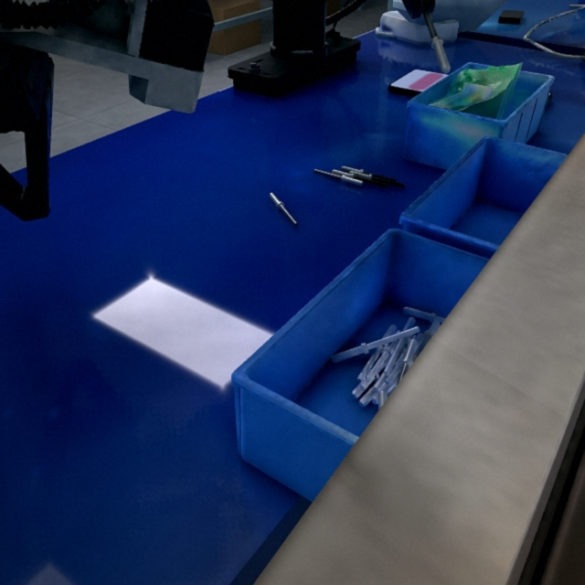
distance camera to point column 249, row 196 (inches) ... 18.1
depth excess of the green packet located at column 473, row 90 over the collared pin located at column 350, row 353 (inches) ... 6.4
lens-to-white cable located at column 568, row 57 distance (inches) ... 29.5
